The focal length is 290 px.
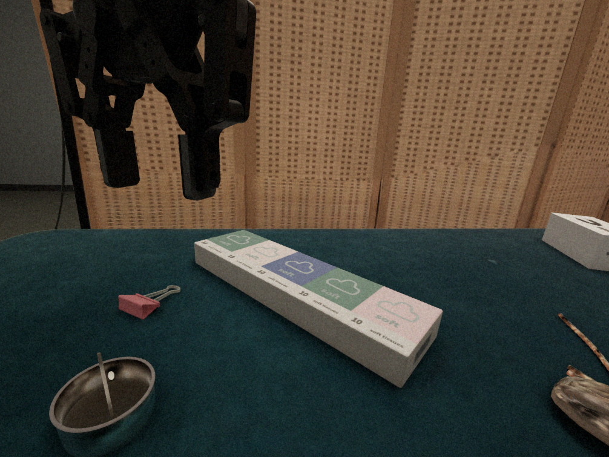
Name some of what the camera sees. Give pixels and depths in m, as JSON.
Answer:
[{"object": "long white pack", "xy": [402, 330], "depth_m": 0.222}, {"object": "small white box", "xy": [585, 234], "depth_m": 0.445}, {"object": "round silver metal container", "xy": [114, 395], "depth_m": 0.180}, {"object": "pink binder clip", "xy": [131, 305], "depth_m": 0.265}]

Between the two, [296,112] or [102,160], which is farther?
[296,112]

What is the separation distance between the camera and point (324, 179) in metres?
0.99

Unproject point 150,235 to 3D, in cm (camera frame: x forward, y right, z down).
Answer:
(45.9, -24.5, 1.1)

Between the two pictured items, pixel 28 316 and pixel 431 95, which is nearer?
pixel 28 316

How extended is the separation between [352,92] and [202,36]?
1.506ft

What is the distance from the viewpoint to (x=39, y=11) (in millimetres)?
687

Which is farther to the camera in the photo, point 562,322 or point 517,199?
point 517,199

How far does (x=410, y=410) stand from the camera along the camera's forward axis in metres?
0.19

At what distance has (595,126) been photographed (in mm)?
934

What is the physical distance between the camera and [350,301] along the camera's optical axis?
0.26m

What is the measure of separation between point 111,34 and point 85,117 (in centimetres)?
5.3

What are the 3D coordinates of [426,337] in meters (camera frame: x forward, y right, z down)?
(0.226, 0.096, 0.086)

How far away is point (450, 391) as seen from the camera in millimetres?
206

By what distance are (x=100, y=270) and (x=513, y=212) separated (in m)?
1.13

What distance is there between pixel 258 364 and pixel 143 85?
0.701 ft

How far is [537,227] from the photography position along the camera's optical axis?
3.242 ft

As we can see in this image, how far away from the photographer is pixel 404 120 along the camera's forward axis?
0.96 metres
